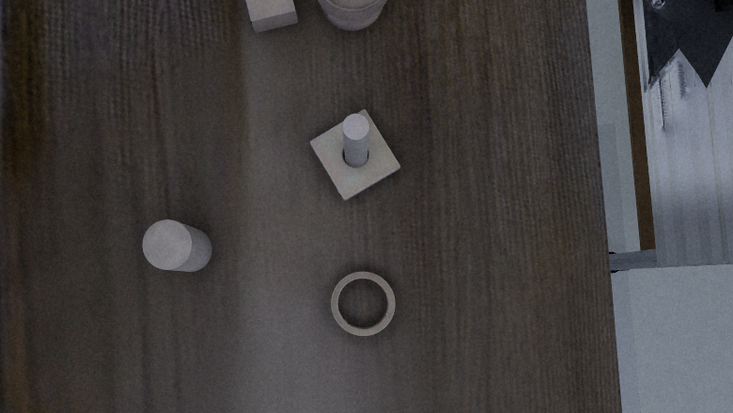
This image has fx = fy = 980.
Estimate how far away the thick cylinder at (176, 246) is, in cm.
57.2
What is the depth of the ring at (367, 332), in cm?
61.8
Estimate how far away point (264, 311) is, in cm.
64.9
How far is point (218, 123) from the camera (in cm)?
66.5
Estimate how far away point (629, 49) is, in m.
1.19
